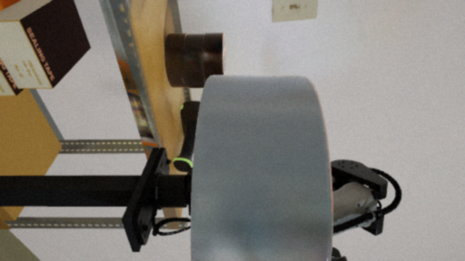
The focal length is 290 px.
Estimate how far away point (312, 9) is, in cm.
74.1
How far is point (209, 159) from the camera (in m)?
0.110
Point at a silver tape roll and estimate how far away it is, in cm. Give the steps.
Pixel: (259, 196)
Edges: (192, 168), (331, 168)
Size in pixels = 331 − 192 = 139 px
True size ≈ 5.1 cm
Depth = focal length × true size ÷ size in pixels = 290 × 5.1 ÷ 139 = 10.6 cm
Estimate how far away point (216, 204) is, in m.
0.107
